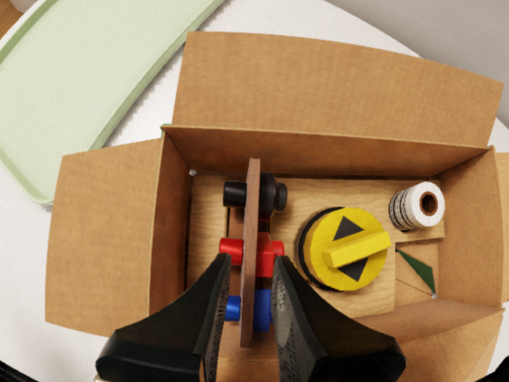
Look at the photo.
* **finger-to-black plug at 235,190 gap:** 0.068 metres.
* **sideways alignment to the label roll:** Right: 0.139 metres.
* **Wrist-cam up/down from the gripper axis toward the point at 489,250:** Down.
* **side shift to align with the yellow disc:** Right: 0.052 metres.
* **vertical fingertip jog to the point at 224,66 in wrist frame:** Up: 0.087 metres.
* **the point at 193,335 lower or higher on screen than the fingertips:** Lower.
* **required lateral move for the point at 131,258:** Left.
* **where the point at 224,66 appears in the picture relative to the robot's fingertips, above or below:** Above.
